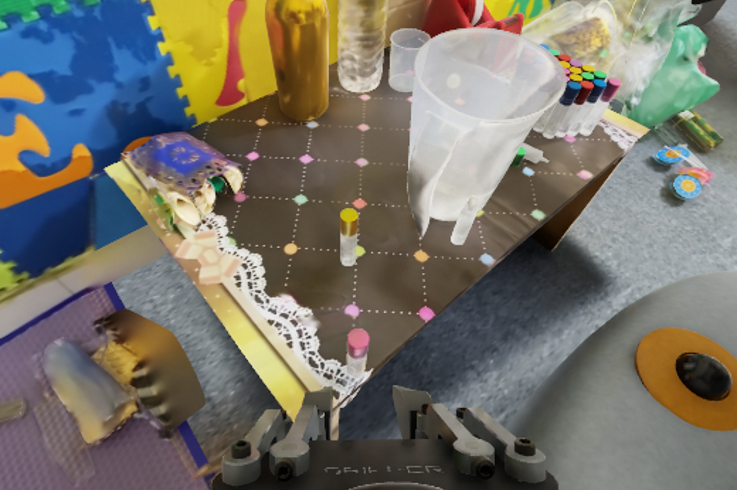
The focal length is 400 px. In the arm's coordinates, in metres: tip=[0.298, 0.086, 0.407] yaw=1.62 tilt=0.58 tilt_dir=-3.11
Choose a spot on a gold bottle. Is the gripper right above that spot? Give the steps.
Gold bottle: at (305, 51)
Spot straight below the gripper: (349, 474)
Gap right in the image ≈ -0.055 m
Gap up in the image ≈ 0.413 m
Image right, in the arm's axes = (cos(yaw), sin(yaw)) = (cos(1.62), sin(1.62)) = (-0.049, 0.999)
Image up, in the arm's axes = (-sin(yaw), cos(yaw)) = (-0.999, -0.049)
Move = gap right · image right + gap up · image up = -0.055 · (-0.049, 0.999) + 0.413 · (-0.999, -0.049) = (-0.410, -0.075) m
Goal = tip + move = (0.298, 0.086) + (-0.410, -0.075) = (-0.112, 0.011) m
Distance to move = √((-0.410)² + (-0.075)²) = 0.417 m
Lined up (within 0.02 m)? 0.417 ≥ 0.02, so no
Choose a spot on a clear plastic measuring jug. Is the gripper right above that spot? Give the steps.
Clear plastic measuring jug: at (467, 133)
Spot straight below the gripper: (349, 474)
Gap right in the image ≈ 0.097 m
Gap up in the image ≈ 0.221 m
Image right, in the arm's axes = (cos(yaw), sin(yaw)) = (cos(1.62), sin(1.62)) = (-0.049, 0.999)
Image up, in the arm's axes = (-sin(yaw), cos(yaw)) = (-0.999, -0.049)
Move = gap right · image right + gap up · image up = 0.097 · (-0.049, 0.999) + 0.221 · (-0.999, -0.049) = (-0.226, 0.086) m
Goal = tip + move = (0.298, 0.086) + (-0.226, 0.086) = (0.072, 0.172) m
Distance to move = √((-0.226)² + 0.086²) = 0.242 m
Lined up (within 0.02 m)? 0.242 ≥ 0.02, so no
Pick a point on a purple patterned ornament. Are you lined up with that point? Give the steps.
Purple patterned ornament: at (192, 166)
Spot straight below the gripper: (349, 474)
Gap right in the image ≈ -0.186 m
Gap up in the image ≈ 0.290 m
Image right, in the arm's axes = (cos(yaw), sin(yaw)) = (cos(1.62), sin(1.62)) = (-0.049, 0.999)
Image up, in the arm's axes = (-sin(yaw), cos(yaw)) = (-0.999, -0.049)
Move = gap right · image right + gap up · image up = -0.186 · (-0.049, 0.999) + 0.290 · (-0.999, -0.049) = (-0.281, -0.200) m
Goal = tip + move = (0.298, 0.086) + (-0.281, -0.200) = (0.017, -0.114) m
Distance to move = √((-0.281)² + (-0.200)²) = 0.345 m
Lined up (within 0.02 m)? 0.345 ≥ 0.02, so no
